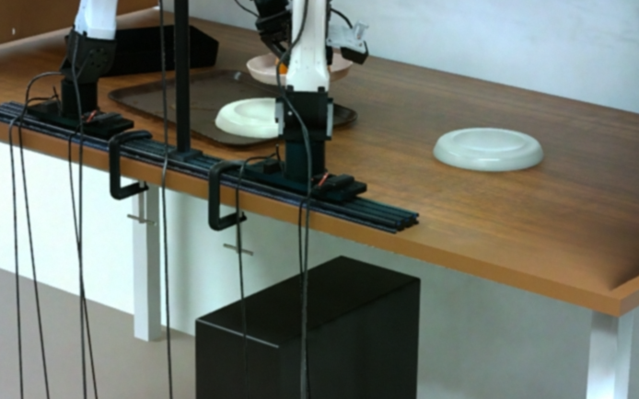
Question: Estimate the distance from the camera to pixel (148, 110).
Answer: ~343 centimeters

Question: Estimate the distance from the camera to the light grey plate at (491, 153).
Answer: ~315 centimeters

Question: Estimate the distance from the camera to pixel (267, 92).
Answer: ~356 centimeters

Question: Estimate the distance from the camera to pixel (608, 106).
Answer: ~351 centimeters

